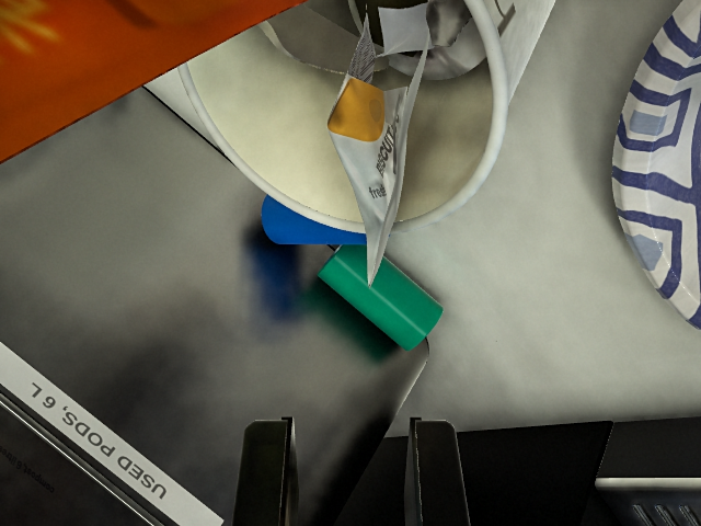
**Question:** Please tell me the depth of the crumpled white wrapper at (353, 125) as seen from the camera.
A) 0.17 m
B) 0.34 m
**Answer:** A)

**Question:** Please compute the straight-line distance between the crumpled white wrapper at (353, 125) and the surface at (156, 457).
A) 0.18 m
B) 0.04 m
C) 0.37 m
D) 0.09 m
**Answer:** A)

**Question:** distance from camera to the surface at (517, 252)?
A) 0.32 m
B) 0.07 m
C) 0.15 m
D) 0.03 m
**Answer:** A)

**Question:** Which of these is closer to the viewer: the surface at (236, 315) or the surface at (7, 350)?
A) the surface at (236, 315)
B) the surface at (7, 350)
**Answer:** B)

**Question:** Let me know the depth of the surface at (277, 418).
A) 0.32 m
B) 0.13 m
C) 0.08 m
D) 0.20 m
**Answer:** A)

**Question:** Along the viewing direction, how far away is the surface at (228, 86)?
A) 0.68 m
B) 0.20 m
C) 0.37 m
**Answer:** B)

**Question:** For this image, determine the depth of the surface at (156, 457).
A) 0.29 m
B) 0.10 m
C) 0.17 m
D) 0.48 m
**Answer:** A)

